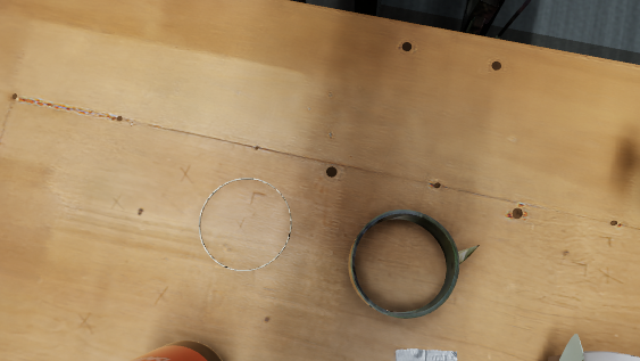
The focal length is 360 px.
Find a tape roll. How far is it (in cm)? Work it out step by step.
Pixel: (443, 240)
Opposite edges: (357, 236), (452, 292)
Size in the image = √((452 − 357)² + (292 − 236)²) = 110 px
Physical size ≈ 8.3 cm
Distance = focal length × physical size ÷ size in the image = 360 × 8.3 ÷ 110 = 27.2 cm
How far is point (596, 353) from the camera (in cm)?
23.5
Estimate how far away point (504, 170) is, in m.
0.31
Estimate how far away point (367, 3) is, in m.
1.08
